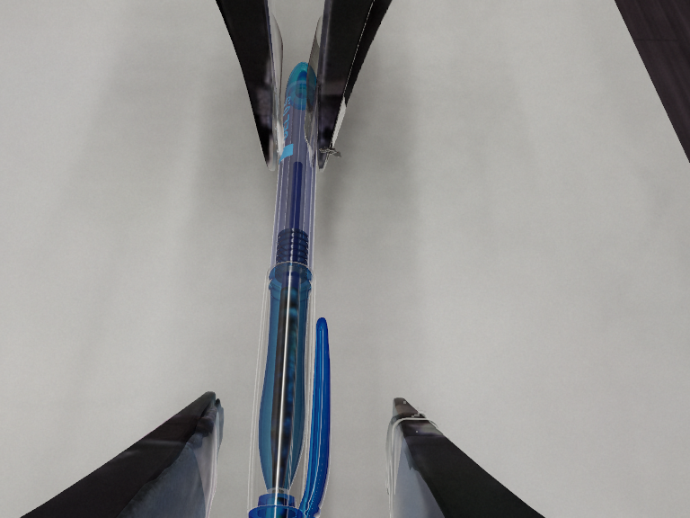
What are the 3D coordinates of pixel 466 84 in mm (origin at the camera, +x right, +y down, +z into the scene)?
(54, -77, 278)

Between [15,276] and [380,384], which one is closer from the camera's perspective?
[380,384]

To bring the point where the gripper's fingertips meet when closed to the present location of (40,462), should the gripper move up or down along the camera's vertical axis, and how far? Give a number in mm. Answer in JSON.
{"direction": "down", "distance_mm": 27}

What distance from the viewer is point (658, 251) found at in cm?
22.5

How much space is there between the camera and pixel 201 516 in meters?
0.100

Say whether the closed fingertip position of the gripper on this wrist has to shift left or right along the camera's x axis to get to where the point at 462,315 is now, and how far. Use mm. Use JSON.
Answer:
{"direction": "right", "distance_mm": 46}

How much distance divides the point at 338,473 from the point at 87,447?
0.236 ft

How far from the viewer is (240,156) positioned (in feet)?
0.817

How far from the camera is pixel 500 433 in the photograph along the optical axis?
184mm

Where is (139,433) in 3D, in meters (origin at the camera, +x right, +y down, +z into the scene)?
(-0.059, 0.051, 0.182)

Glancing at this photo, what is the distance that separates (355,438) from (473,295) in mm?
64

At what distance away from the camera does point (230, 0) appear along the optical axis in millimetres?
162

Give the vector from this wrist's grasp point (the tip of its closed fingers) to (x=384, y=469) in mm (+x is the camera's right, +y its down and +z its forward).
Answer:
(19, 29, 59)

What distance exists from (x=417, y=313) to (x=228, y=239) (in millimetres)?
72

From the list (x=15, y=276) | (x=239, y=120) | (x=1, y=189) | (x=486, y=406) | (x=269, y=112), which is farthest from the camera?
(x=239, y=120)

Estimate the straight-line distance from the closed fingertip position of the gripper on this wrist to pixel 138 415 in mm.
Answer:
87

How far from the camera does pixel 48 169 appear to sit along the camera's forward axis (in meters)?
0.243

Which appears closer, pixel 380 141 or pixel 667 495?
pixel 667 495

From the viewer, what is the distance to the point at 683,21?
57.30 inches

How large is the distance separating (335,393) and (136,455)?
0.105 m

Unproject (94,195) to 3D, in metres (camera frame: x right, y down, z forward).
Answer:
(-0.094, -0.024, 0.236)

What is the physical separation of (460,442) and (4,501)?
0.127m

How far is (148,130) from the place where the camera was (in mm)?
257

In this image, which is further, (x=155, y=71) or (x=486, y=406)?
(x=155, y=71)

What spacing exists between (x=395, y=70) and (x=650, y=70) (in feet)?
4.187

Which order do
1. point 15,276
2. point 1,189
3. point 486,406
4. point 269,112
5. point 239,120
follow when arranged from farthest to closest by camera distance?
point 239,120 > point 1,189 > point 15,276 > point 486,406 > point 269,112

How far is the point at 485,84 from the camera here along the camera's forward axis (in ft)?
0.911
